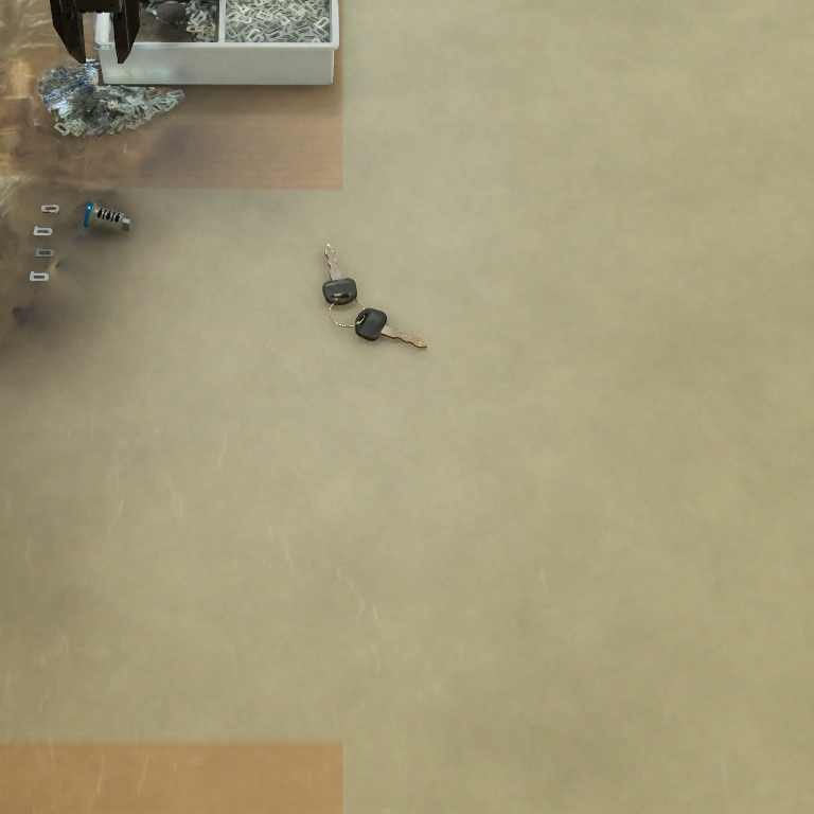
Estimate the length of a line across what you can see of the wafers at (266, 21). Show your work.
True size ≈ 4.7 cm
Edges: (239, 21), (308, 21)
Apparent size = 308 − 239 = 69 px
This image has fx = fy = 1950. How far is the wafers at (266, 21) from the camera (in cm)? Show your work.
Depth = focal length × true size ÷ apparent size = 1950 × 4.7 ÷ 69 = 132.8 cm
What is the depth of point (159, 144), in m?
1.300
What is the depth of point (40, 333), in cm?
121.8
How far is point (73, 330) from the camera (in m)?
1.220
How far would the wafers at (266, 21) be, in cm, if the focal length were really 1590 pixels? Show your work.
Depth = focal length × true size ÷ apparent size = 1590 × 4.7 ÷ 69 = 108.3 cm
